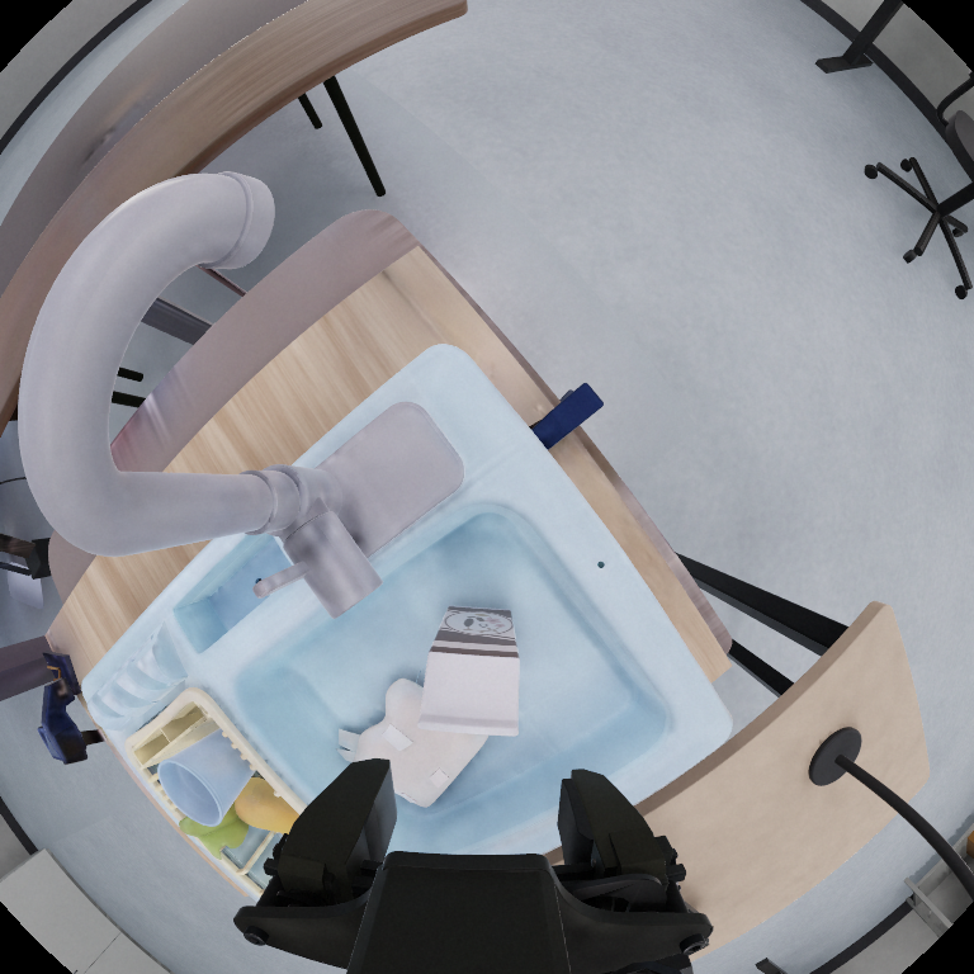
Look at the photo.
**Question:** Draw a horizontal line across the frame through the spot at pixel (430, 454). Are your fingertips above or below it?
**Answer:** below

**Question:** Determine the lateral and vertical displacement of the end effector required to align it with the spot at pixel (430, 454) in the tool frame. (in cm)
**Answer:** left by 2.1 cm, then up by 11.2 cm

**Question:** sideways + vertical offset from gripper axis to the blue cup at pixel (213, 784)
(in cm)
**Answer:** left by 14.9 cm, then down by 6.8 cm

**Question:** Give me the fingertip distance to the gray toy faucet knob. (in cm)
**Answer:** approx. 8.8 cm

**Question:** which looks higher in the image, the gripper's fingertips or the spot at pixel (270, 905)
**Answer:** the gripper's fingertips

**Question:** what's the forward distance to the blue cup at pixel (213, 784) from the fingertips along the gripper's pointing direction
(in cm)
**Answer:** approx. 5.9 cm

